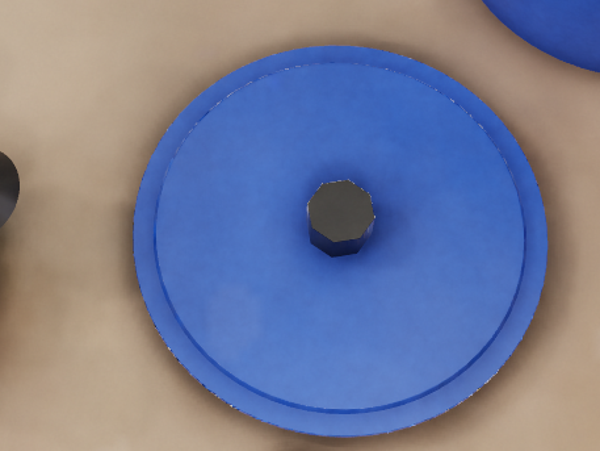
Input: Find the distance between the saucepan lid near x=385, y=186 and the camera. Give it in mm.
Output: 488
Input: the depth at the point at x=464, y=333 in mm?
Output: 469
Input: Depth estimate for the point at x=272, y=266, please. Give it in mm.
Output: 476
